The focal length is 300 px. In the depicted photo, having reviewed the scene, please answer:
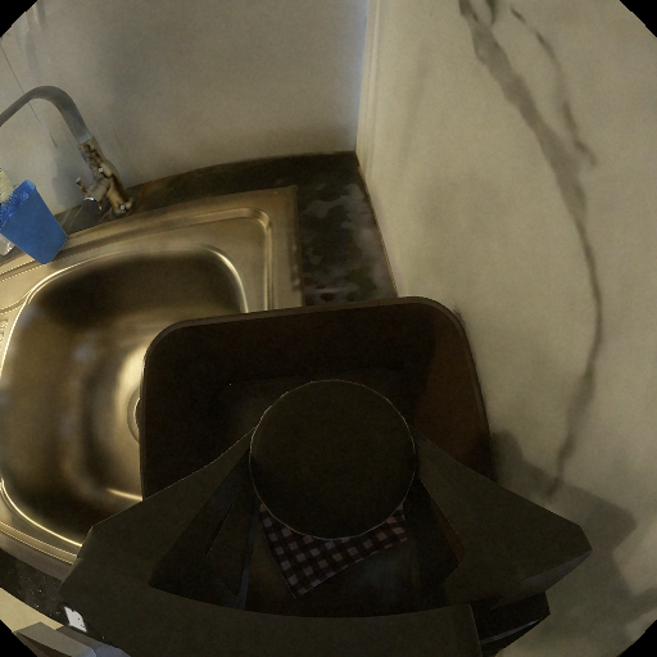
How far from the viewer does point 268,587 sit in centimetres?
17.9

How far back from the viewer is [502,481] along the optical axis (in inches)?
4.95

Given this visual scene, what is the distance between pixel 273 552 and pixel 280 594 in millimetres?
50

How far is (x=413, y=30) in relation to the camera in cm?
13.2

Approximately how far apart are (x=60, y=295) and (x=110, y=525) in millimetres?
490

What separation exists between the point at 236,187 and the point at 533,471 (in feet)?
1.344

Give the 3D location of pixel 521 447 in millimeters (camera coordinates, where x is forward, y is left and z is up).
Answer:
(112, -89, -55)

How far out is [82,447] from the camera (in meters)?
0.375

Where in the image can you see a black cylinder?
(306, 449)

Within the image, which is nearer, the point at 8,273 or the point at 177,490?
the point at 177,490

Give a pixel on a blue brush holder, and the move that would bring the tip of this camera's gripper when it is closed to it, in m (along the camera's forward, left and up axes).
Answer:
(27, 223), offset (0.130, 0.399, 0.180)

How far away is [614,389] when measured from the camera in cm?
6.3

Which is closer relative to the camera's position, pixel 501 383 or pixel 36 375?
pixel 501 383

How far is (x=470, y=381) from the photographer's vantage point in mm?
151

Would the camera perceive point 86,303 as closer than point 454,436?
No

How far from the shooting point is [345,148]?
379 millimetres

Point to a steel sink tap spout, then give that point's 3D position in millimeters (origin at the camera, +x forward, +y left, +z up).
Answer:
(72, 112), at (189, 290, 245)

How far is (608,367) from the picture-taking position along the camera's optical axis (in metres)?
0.065

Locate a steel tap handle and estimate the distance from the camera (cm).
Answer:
[96,195], 26.8 cm

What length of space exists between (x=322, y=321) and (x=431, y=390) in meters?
0.095

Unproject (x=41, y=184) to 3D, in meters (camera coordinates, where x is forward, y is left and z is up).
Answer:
(0.290, 0.464, 0.234)
